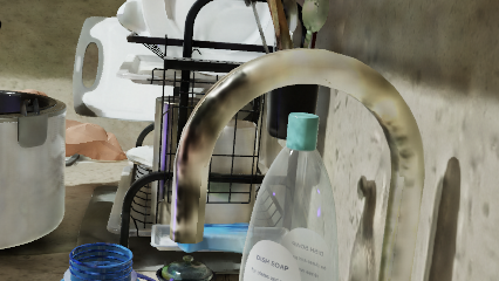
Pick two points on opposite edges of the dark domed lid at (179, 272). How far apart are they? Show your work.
Physical size ≈ 8.2 cm
Edge pixels: (156, 272), (214, 272)
Apparent size = 214 − 156 = 58 px
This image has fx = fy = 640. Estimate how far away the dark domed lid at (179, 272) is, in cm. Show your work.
Distance = focal length × physical size / apparent size = 640 × 8.2 / 58 = 90.5 cm
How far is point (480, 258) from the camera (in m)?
0.436
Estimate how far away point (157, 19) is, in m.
0.908
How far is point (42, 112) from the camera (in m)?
0.912
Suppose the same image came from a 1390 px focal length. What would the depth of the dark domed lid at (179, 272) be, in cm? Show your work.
Distance = focal length × physical size / apparent size = 1390 × 8.2 / 58 = 196.5 cm
